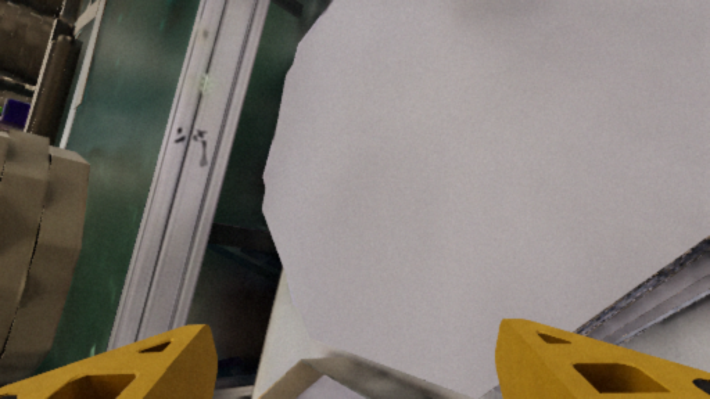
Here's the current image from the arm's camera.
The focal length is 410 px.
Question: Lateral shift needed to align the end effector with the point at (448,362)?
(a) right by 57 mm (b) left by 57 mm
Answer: (a)

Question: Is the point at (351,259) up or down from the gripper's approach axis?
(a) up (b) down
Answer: (b)

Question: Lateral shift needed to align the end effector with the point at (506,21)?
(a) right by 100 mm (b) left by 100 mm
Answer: (a)

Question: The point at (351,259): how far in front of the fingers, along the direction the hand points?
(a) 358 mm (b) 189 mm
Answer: (b)

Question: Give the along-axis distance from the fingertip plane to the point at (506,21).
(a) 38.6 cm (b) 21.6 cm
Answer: (b)

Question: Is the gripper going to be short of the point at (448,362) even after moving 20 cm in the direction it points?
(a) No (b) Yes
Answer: (a)

